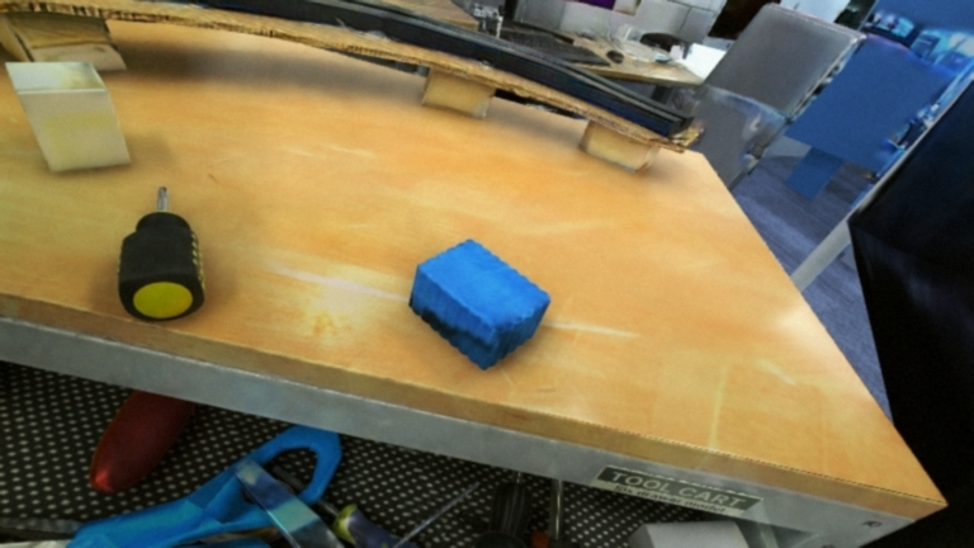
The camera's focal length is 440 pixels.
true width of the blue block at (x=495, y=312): 7.1 centimetres
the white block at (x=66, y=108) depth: 25.1 centimetres
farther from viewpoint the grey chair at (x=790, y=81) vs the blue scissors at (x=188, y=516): the grey chair
